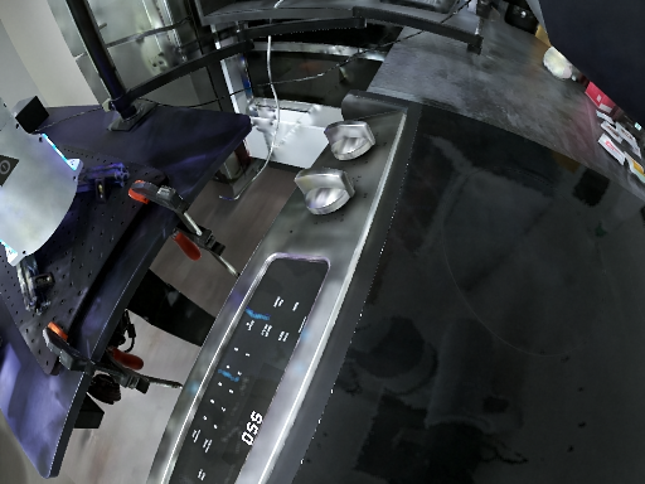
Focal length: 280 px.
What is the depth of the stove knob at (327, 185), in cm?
26.9
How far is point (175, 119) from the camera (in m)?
0.412
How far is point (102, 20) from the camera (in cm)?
66.5
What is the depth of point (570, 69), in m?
0.414
